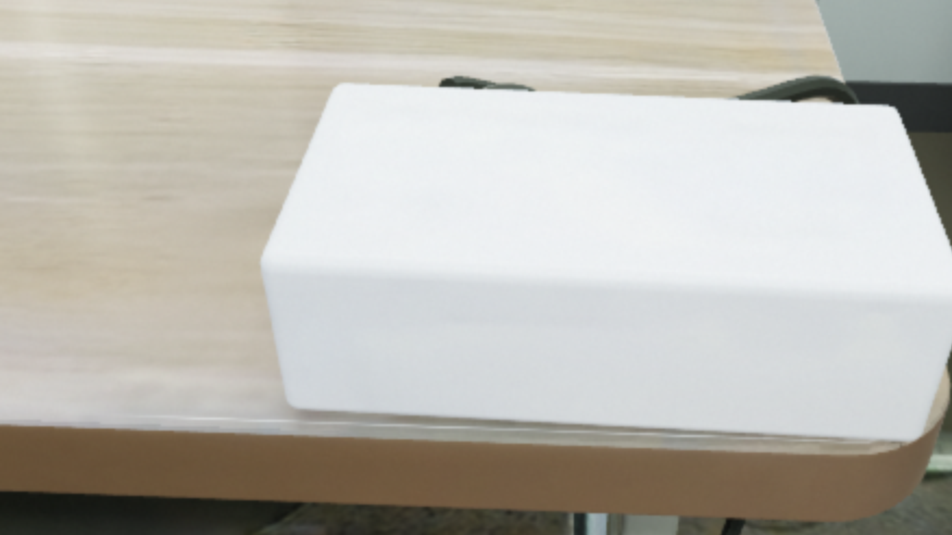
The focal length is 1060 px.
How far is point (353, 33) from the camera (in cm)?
38.9
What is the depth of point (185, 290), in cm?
27.1
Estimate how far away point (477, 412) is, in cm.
23.0
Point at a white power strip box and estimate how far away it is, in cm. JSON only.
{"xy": [857, 292], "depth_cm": 20.4}
